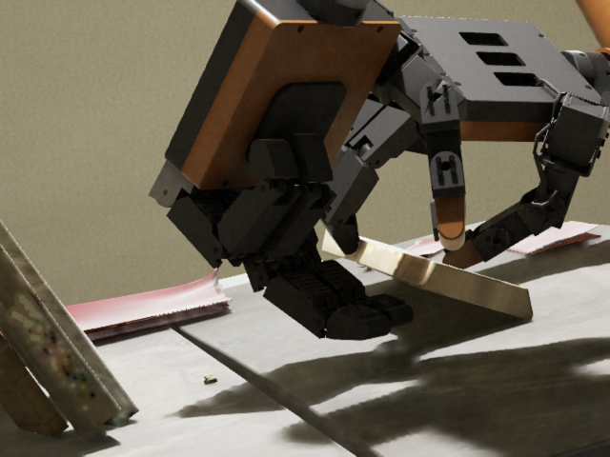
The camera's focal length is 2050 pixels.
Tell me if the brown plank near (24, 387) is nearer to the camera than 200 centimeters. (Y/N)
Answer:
Y
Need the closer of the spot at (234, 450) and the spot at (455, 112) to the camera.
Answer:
The spot at (234, 450)
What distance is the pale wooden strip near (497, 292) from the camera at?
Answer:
About 125 centimeters
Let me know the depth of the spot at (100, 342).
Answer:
About 174 centimeters
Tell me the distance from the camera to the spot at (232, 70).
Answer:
About 120 centimeters
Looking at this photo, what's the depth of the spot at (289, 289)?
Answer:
About 127 centimeters
